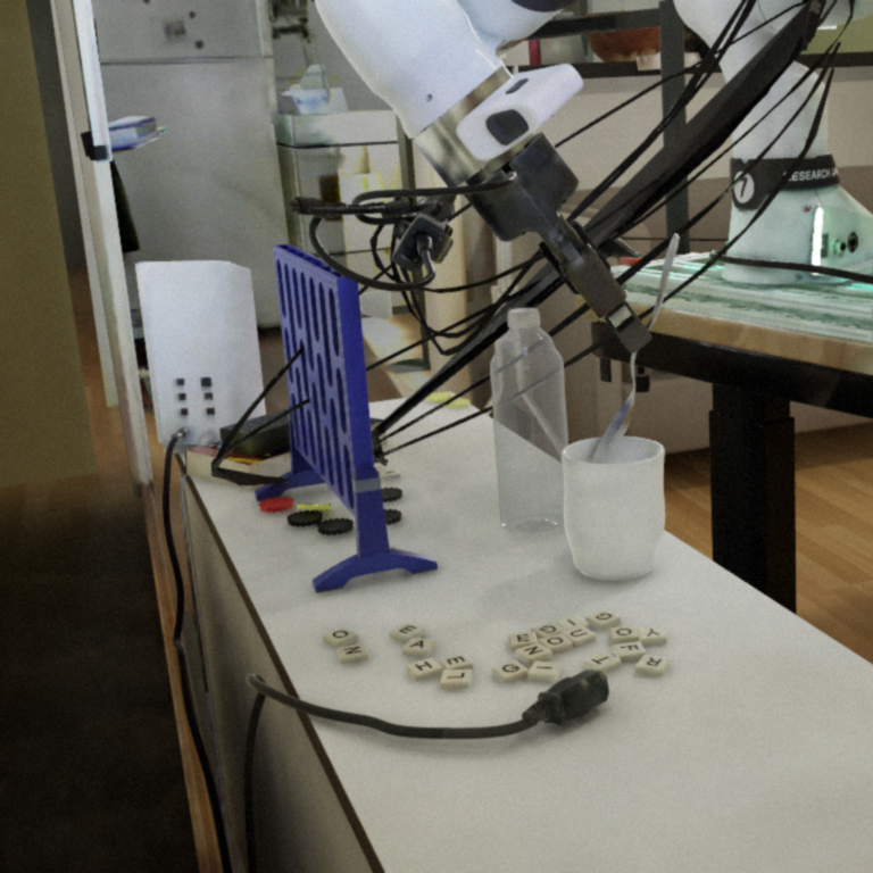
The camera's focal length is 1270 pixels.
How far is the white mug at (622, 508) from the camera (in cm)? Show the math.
Actual size ≈ 8.0 cm
Opposite edges: (563, 508), (664, 508)
Size in pixels = 664 − 563 = 101 px
Depth = focal length × actual size ÷ size in pixels = 1270 × 8.0 ÷ 101 = 100.6 cm
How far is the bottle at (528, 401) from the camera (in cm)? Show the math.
Actual size ≈ 17.9 cm
Opposite edges: (524, 328), (537, 534)
Size in pixels = √((537 − 524)² + (534 − 328)²) = 206 px
Depth = focal length × actual size ÷ size in pixels = 1270 × 17.9 ÷ 206 = 110.4 cm
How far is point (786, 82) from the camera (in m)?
1.407
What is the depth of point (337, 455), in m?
1.068
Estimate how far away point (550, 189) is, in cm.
92.2
